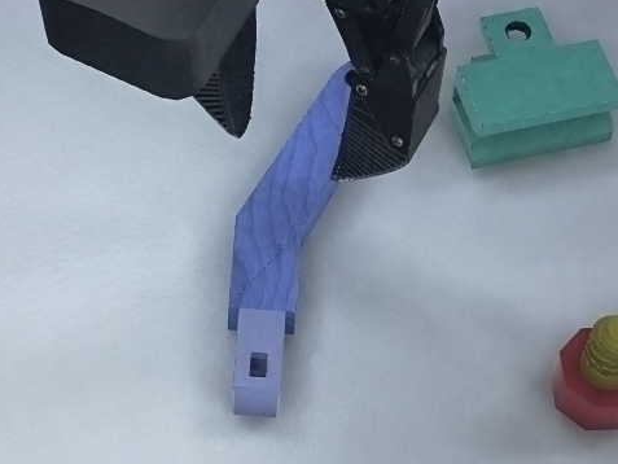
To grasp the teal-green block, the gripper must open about seven centimetres.
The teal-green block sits sixty-nine centimetres from the camera.
